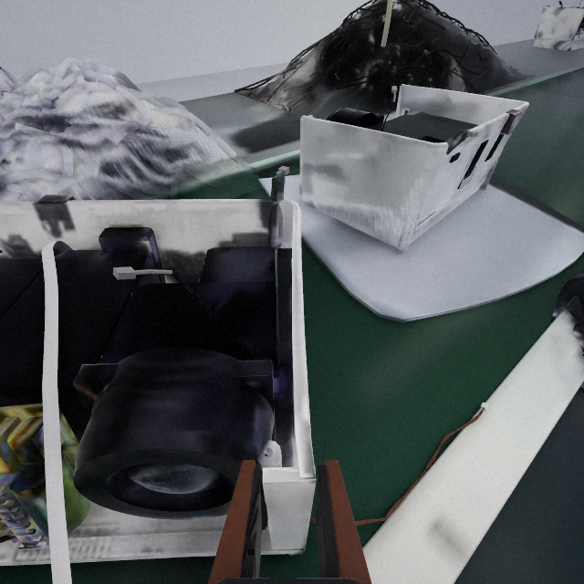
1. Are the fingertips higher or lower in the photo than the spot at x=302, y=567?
The fingertips are higher in the photo.
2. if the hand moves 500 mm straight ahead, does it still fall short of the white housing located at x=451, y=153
no
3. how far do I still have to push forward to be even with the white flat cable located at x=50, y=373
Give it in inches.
The remaining forward travel before the fingers are even with the white flat cable located at x=50, y=373 is 1.5 in.
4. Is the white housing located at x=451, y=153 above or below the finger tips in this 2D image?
The white housing located at x=451, y=153 appears above the finger tips in the 2D image.
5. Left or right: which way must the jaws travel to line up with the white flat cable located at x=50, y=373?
The white flat cable located at x=50, y=373 is positioned to the gripper's left.
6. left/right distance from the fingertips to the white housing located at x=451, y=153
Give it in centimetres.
Laterally, the white housing located at x=451, y=153 lies away from the gripper tips by 14.8 cm to the right.
